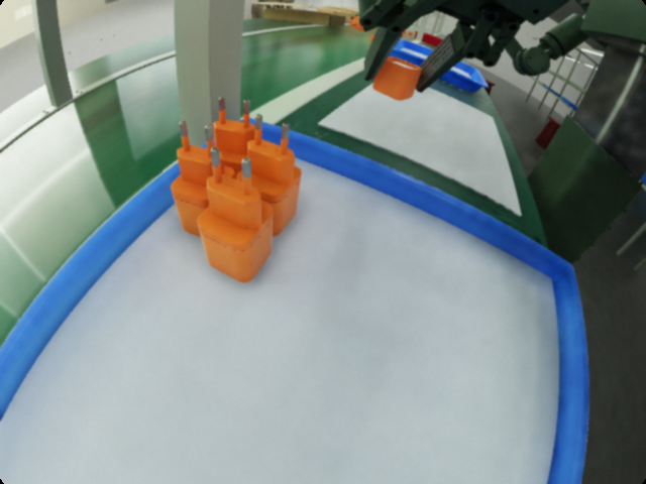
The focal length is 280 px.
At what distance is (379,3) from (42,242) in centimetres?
31.7

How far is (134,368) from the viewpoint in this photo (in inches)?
4.35

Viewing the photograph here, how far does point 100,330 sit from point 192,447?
0.277 ft

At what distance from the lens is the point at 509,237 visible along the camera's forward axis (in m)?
0.201

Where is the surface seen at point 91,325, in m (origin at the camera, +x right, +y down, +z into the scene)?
(-0.136, 0.049, 0.117)

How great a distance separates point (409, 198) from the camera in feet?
0.733

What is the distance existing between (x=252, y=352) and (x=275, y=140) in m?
0.186

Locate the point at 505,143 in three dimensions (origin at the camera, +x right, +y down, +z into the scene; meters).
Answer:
(0.350, -0.189, 0.428)

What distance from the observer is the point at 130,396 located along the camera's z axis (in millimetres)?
101

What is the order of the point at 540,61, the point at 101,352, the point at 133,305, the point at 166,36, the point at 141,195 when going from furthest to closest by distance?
the point at 166,36, the point at 540,61, the point at 141,195, the point at 133,305, the point at 101,352

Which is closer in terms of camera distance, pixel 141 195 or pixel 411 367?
pixel 411 367

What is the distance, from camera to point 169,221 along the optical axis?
175 mm

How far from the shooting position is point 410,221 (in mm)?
214

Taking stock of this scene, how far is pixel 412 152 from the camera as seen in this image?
30.4 centimetres

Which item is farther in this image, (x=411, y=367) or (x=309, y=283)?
(x=309, y=283)

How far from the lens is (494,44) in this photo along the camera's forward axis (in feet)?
0.443

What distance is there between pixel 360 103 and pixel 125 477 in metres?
0.472
